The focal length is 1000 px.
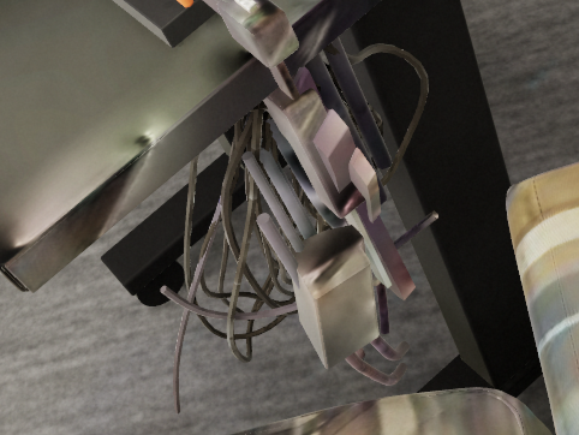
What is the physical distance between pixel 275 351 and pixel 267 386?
0.049m

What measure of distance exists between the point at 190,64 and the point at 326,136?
7.1cm

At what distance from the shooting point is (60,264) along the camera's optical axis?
44.8 cm

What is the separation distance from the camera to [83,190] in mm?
443

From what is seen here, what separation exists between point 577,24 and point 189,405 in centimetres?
74.5

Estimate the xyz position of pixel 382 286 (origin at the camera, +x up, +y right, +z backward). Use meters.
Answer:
(-0.044, 0.059, -0.640)

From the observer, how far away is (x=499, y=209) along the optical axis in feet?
2.771

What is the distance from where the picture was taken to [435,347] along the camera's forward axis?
3.905ft

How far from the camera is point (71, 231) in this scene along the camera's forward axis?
44.2 centimetres

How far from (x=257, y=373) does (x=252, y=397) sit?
0.110 ft

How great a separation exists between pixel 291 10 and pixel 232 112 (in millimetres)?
54

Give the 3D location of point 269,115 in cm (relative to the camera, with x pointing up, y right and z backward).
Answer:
(4.9, -1.0, -49.4)

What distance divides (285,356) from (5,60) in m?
0.791

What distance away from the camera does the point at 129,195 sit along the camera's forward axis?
17.76 inches

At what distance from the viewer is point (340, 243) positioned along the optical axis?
1.775 ft

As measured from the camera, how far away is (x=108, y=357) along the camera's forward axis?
135.5cm

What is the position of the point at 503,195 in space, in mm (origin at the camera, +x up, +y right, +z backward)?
(18, 178, -837)

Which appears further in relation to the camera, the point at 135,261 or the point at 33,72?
the point at 135,261

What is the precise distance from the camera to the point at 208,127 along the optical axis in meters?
0.458
